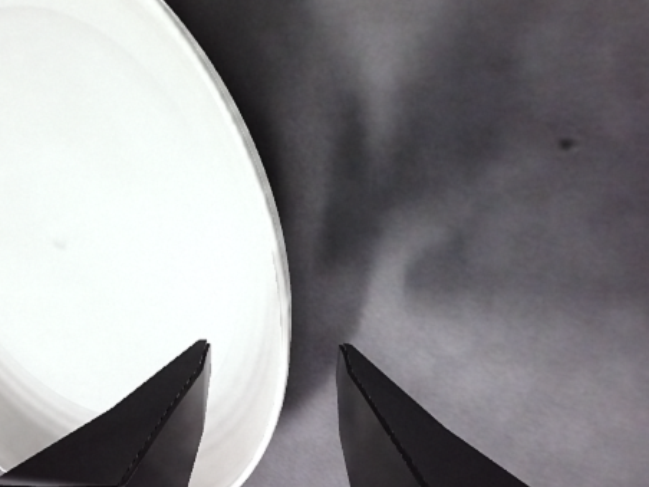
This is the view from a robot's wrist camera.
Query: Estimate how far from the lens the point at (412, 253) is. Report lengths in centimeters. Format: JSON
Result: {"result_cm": 13.5}
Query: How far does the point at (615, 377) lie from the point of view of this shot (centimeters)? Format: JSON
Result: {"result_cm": 12.7}
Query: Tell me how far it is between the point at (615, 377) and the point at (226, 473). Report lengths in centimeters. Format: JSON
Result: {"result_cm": 10.4}
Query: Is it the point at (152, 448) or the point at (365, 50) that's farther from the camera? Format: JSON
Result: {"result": "point at (365, 50)"}
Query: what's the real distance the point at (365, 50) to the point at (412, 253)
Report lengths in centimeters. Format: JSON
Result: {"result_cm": 4.8}
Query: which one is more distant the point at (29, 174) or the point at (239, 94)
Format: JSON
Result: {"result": "point at (29, 174)"}
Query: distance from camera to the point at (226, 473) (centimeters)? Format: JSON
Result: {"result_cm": 15.4}
